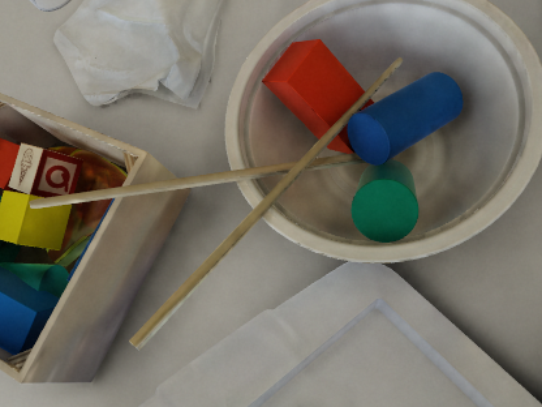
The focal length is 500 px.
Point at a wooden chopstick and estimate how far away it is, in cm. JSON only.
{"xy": [160, 312], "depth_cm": 21.4}
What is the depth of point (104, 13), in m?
0.388
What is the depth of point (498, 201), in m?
0.213
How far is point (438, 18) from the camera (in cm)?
26.4
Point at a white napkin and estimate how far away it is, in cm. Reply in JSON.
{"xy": [168, 15], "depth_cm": 36.3}
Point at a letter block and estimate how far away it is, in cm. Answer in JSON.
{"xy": [63, 180], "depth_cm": 31.0}
